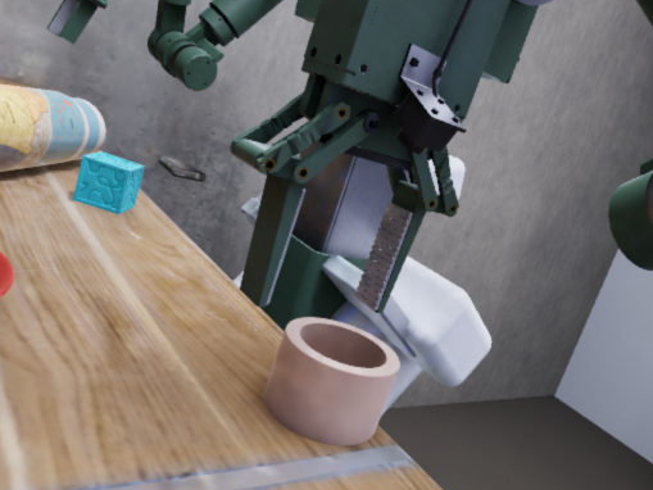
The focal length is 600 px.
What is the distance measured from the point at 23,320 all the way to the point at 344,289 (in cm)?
48.3

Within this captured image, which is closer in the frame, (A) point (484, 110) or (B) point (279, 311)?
(B) point (279, 311)

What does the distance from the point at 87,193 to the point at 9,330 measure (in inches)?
12.44

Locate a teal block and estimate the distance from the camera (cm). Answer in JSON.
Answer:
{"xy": [103, 186], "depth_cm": 67.2}

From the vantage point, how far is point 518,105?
2.139 m

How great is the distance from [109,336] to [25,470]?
143 millimetres

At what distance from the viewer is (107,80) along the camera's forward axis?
1410 millimetres

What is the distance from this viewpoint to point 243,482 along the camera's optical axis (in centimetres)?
30.9

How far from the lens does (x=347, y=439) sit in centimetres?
36.9

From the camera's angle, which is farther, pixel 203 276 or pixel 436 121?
pixel 203 276

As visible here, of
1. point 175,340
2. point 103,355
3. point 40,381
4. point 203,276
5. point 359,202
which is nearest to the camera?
point 40,381

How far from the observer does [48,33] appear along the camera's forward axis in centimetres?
132.1

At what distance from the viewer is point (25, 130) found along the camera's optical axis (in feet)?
2.147

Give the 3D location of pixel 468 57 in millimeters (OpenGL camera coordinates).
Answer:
(79, 104, -330)

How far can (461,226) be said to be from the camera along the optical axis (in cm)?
220.3

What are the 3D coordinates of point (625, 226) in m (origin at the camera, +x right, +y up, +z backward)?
(0.207, 0.013, -0.400)

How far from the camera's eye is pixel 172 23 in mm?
1130

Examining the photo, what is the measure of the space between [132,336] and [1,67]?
43.66 inches

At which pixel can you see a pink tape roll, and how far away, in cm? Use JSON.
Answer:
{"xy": [356, 379], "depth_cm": 35.6}
